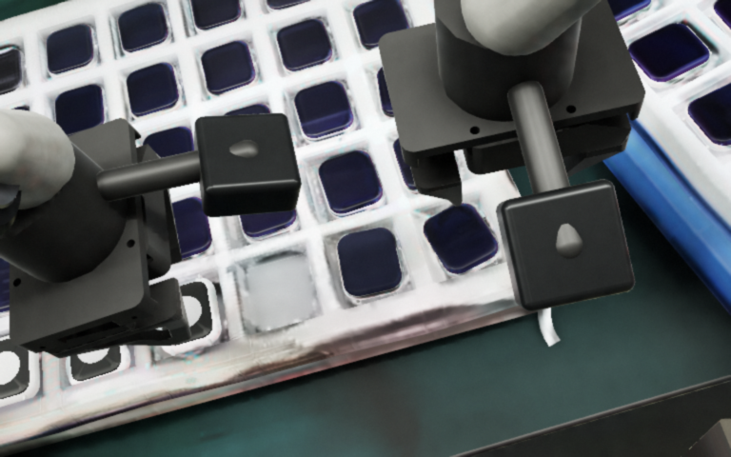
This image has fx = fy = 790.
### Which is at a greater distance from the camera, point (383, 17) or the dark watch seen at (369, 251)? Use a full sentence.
In this photo, of point (383, 17) and the dark watch seen at (369, 251), the more distant one is point (383, 17).

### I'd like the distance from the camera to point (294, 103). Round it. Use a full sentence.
From the viewpoint of this photo, point (294, 103) is 21 in away.

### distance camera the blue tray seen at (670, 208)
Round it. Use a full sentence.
From the viewpoint of this photo, the blue tray seen at (670, 208) is 19 in away.

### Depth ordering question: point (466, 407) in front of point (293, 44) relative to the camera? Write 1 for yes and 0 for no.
1

